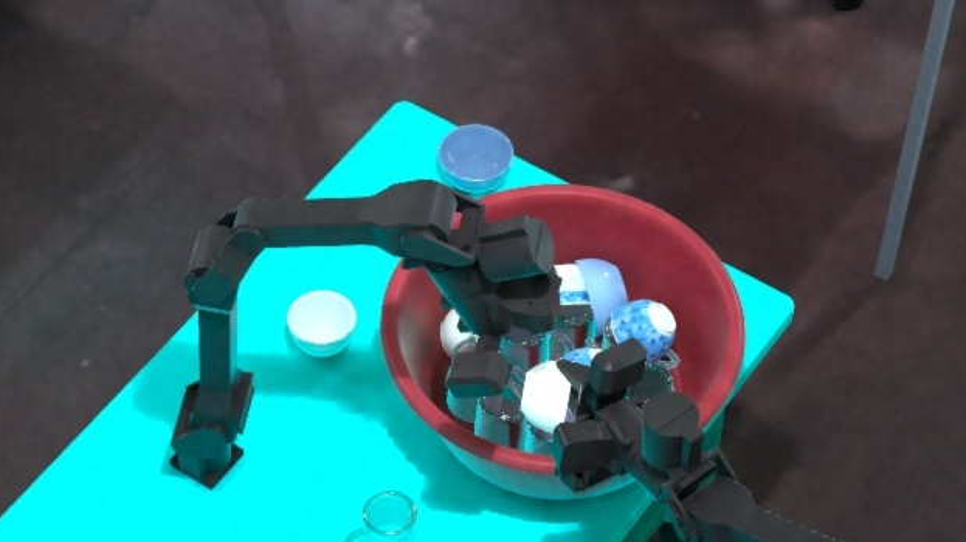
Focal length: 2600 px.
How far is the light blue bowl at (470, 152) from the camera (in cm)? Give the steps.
Actual size: about 9.4 cm
Opposite edges: (438, 157), (512, 157)
Size in pixels = 512 - 438 = 74 px
Distance from the camera = focal length * actual size / size in pixels = 2600 * 9.4 / 74 = 330.3 cm
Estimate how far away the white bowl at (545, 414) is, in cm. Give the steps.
Actual size: about 7.4 cm
Opposite edges: (540, 428), (552, 361)
Size in pixels = sqrt((552 - 540)^2 + (428 - 361)^2) = 68 px
Distance from the camera = focal length * actual size / size in pixels = 2600 * 7.4 / 68 = 282.9 cm
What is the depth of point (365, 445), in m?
3.069
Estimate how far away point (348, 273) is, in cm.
322.9
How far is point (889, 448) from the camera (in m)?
3.900
